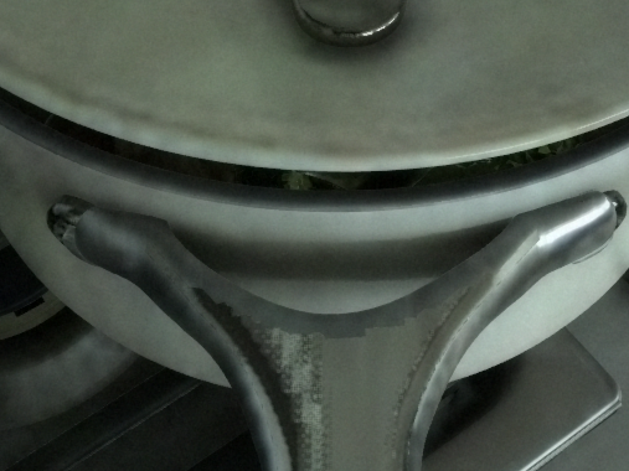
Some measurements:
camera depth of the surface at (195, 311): 6.5 in
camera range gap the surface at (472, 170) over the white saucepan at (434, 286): 4.6 in
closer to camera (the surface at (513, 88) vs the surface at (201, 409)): The surface at (513, 88)
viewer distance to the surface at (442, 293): 6.4 in
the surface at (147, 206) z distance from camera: 6.7 in
